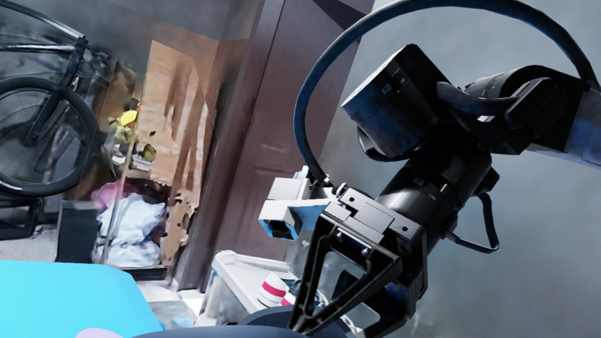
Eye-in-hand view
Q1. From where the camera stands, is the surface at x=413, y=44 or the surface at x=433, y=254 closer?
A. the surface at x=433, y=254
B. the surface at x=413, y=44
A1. B.

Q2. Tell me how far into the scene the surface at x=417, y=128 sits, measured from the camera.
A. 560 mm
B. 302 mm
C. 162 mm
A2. B.

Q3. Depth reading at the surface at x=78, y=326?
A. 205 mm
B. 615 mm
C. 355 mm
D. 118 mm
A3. B.

